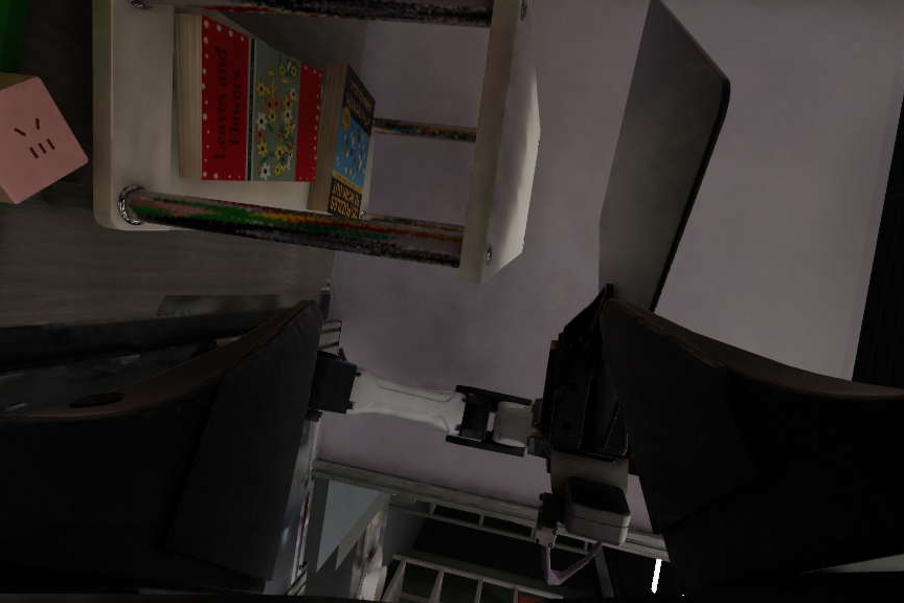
Q1. Find the left/right offset of the red book at 268,112 relative to the tips of the gripper. Tell me briefly.
A1. Best guess: 199 millimetres to the left.

Q2. The black clipboard at 648,218: how far in front of the fingers, along the direction the hand points? Tell me briefly.
A2. Still 95 millimetres.

Q3. Are the gripper fingertips closer than 200 millimetres to the spot at pixel 239,207? (yes/no)
A3. No.

Q4. The spot at pixel 360,248 or the spot at pixel 34,276: which one is nearer the fingertips? Answer in a sentence.
A4. The spot at pixel 360,248 sits closer.

Q5. From the tips of the fingers, how far forward along the approach axis is the red book at 268,112? Tell me briefly.
A5. Estimated 350 millimetres.

